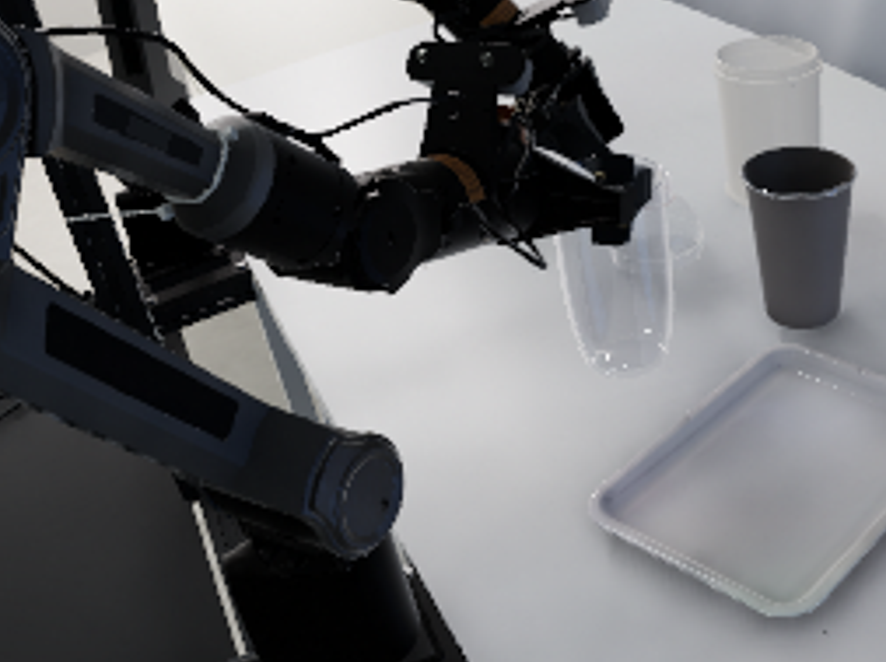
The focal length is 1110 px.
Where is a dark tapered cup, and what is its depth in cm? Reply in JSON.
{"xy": [807, 271], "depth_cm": 80.3}
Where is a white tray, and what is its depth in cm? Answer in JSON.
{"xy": [740, 478], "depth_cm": 72.7}
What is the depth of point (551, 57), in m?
0.857
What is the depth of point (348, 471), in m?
0.518
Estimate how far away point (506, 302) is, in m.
0.954
